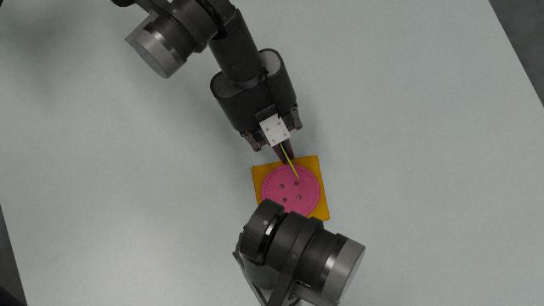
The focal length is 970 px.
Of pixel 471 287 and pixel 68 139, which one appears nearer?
pixel 471 287

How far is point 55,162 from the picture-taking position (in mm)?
1361

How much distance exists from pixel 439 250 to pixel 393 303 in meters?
0.10

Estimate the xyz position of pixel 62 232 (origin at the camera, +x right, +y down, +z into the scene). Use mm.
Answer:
(-285, 108, 1322)

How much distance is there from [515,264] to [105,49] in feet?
2.15

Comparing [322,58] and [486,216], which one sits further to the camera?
[322,58]

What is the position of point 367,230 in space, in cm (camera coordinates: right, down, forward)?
(12.9, 10.5, 130.9)

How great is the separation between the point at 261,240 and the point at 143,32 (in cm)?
27.3

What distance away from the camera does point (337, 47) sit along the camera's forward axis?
4.638 ft

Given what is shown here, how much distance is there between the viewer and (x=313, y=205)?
4.330 feet

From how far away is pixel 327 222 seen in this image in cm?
131.5

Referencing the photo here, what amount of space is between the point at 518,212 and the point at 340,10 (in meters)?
0.39

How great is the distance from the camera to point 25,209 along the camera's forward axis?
4.384 feet

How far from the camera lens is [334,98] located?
138.4 centimetres

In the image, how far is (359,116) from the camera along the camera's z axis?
137.1 centimetres

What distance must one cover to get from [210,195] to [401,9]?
1.305 feet

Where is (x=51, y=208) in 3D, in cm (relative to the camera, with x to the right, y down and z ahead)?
(-30.3, 7.7, 133.5)

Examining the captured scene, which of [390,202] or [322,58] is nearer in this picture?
[390,202]

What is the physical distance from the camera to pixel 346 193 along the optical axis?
1330 millimetres

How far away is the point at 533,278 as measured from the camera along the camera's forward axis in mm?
1278

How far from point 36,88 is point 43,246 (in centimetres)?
23.9
